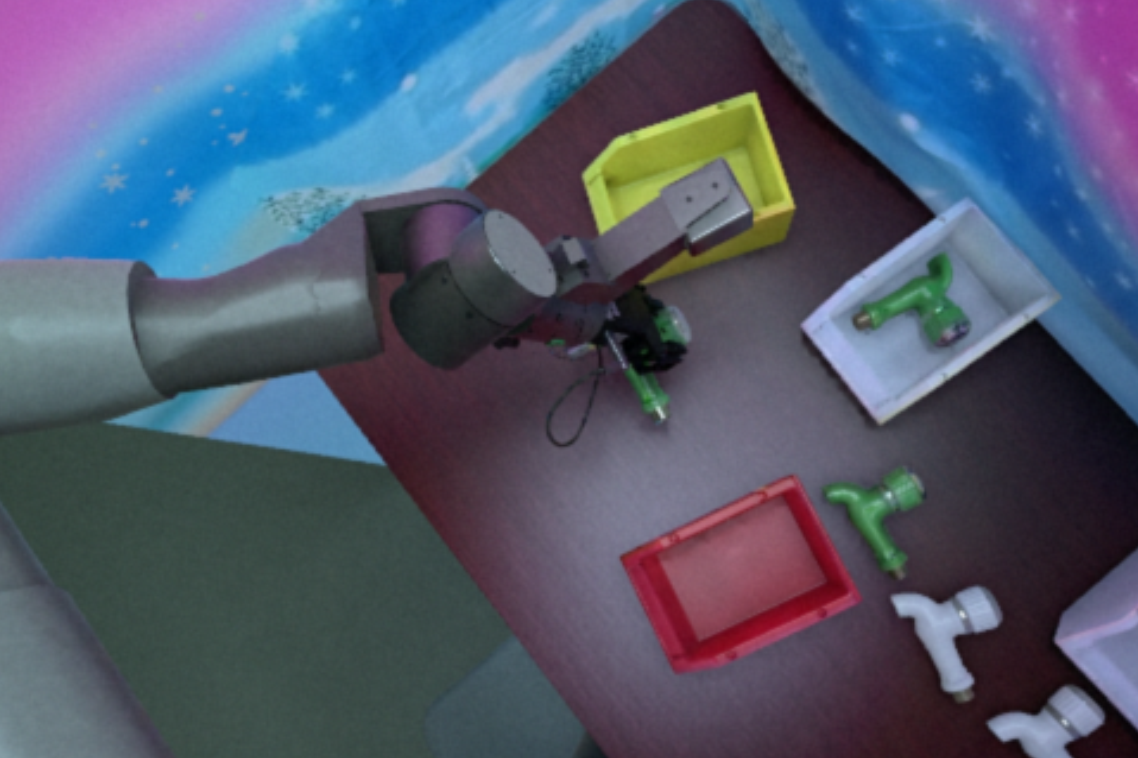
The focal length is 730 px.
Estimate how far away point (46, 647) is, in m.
0.316
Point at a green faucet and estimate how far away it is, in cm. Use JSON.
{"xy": [939, 319], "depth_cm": 67.8}
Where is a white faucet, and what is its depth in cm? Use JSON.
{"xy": [1070, 699], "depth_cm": 63.7}
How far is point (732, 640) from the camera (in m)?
0.657
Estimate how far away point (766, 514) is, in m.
0.716
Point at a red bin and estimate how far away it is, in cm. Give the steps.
Pixel: (761, 535)
Opposite edges: (649, 621), (828, 536)
Span in the image = √((828 − 649)² + (621 − 536)²) = 198 px
Physical span ≈ 18.4 cm
Distance from the camera = focal length × physical span ÷ span in the image = 730 × 18.4 ÷ 198 = 67.8 cm
